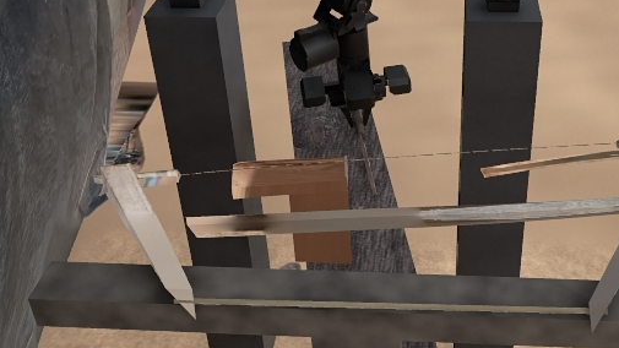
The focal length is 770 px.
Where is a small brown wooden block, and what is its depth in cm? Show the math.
Location: (314, 192)
Endpoints: (231, 188), (348, 182)
Size in the image = sqrt((348 - 231)^2 + (188 - 182)^2) = 117 px
Actual size ≈ 15.2 cm
Depth = focal length * actual size / size in the image = 770 * 15.2 / 117 = 100.0 cm
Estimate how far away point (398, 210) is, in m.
0.946
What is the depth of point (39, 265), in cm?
171.1
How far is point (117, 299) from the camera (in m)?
0.871
